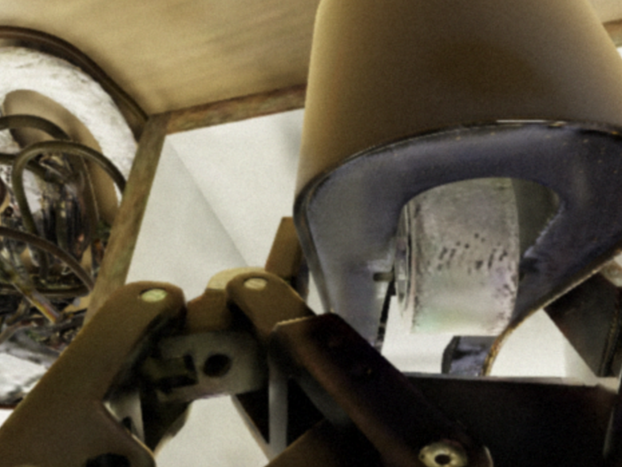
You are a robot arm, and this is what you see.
Q1. How far does the camera sit from the surface at (587, 177)? Tell me briefly.
A1. Close to 96 millimetres.

Q2. The surface at (154, 233) or the surface at (543, 400), farther from camera? Tell me briefly.
A2. The farther one is the surface at (154, 233).

Q3. I want to know how far the looped black cords seen at (115, 171) is from the camera. Tell me briefly.
A3. Its depth is about 270 millimetres.

